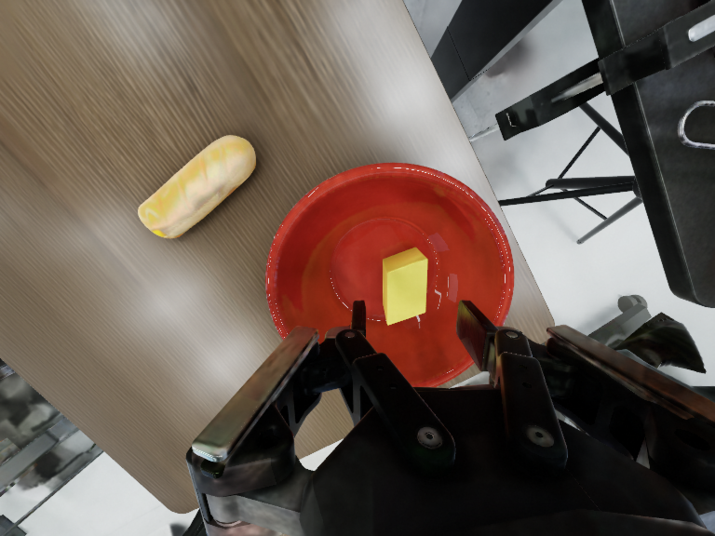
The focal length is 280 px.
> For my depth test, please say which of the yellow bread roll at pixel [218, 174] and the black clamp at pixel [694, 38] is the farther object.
yellow bread roll
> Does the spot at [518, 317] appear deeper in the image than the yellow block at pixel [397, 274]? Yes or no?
Yes
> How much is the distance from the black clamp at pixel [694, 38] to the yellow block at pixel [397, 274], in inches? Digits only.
6.4
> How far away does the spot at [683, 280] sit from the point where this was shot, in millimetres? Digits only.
190
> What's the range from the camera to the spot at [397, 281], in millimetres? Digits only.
187
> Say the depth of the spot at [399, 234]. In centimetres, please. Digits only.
21.6
